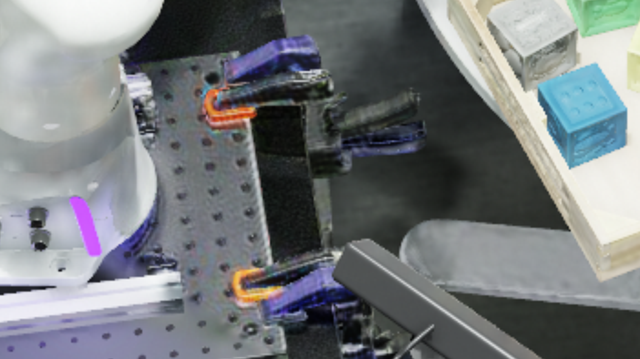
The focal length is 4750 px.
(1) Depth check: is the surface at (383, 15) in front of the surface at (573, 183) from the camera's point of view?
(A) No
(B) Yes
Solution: A
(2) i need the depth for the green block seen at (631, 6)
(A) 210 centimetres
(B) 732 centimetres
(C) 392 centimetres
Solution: C
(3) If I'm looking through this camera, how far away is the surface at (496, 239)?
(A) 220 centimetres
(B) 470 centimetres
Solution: B
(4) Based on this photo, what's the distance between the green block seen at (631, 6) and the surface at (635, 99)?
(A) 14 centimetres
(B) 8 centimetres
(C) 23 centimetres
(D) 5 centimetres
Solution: B
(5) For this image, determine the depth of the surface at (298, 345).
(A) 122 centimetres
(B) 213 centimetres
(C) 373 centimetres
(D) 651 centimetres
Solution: C
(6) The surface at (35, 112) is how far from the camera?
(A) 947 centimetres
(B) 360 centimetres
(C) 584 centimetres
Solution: B
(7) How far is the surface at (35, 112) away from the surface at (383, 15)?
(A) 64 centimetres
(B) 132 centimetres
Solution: B
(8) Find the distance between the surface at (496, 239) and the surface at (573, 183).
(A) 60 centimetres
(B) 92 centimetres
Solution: B
